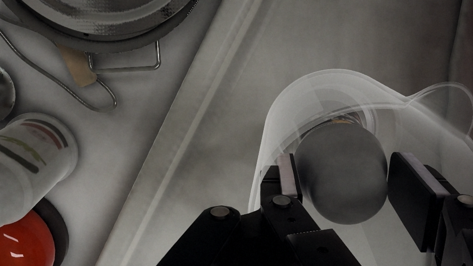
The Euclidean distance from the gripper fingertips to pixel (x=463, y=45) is 9.4 cm.
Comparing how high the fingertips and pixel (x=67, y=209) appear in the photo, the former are higher.
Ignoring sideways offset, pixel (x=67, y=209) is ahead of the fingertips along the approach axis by 6.1 cm.
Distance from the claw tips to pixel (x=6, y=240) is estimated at 17.8 cm.
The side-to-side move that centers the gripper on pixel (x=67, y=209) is 14.9 cm to the left.
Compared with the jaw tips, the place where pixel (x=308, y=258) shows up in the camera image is lower.
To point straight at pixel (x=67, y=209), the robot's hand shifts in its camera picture down.
